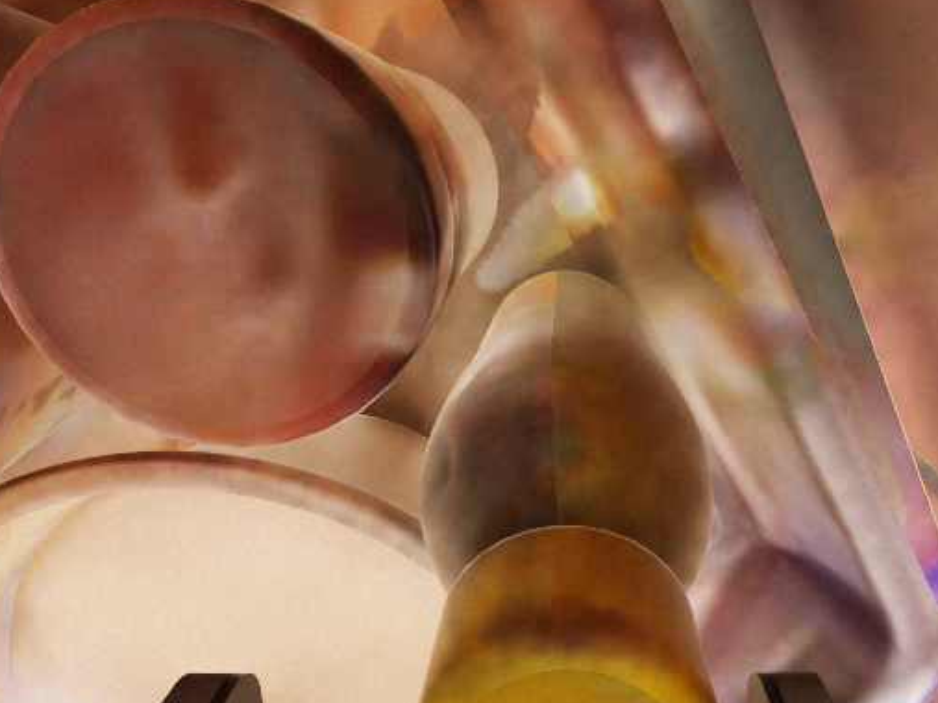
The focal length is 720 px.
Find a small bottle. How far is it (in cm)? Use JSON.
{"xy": [530, 659], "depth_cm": 6.8}
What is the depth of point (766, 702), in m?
0.076
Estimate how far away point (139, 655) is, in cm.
18.7
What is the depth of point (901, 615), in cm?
18.8
